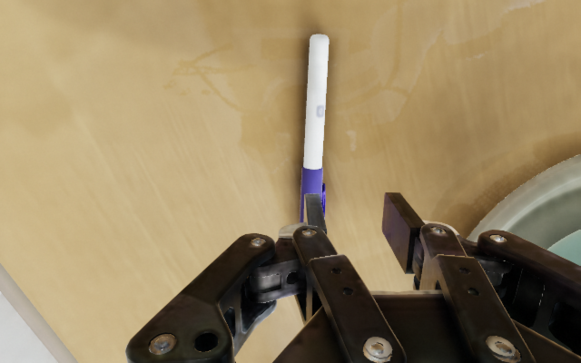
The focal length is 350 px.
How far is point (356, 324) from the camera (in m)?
0.079
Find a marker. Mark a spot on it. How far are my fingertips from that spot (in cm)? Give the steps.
Where the fingertips would meet: pixel (350, 210), depth ≈ 17.3 cm
Marker: pixel (312, 110), depth ≈ 19.9 cm
Ahead = object depth - fingertip depth = 19.9 - 17.3 = 2.6 cm
Right of the fingertips ≈ -1.7 cm
Down from the fingertips ≈ -5.5 cm
Straight-line distance = √(ahead² + right² + down²) = √(2.6² + (-1.7)² + (-5.5)²) = 6.3 cm
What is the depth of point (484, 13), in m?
0.195
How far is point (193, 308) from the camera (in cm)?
9.0
